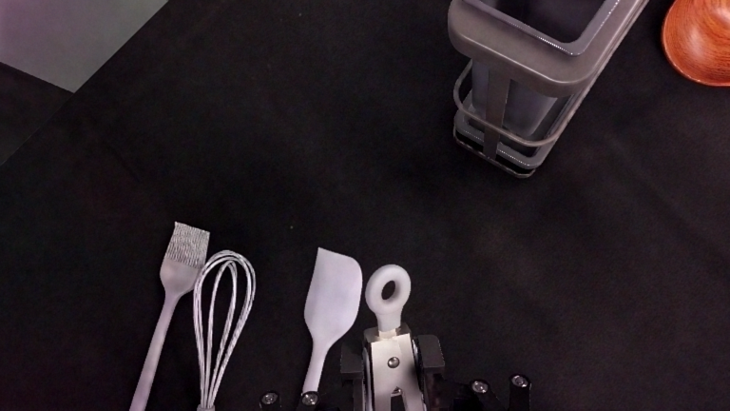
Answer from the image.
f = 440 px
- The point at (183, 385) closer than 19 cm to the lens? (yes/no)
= no
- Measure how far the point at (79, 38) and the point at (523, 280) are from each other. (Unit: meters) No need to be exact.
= 0.73
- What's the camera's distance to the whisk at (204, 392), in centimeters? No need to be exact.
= 32
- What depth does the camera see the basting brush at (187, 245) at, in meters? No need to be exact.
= 0.36
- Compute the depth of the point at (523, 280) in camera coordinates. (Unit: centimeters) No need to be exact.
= 30
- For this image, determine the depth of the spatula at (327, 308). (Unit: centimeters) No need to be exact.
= 33
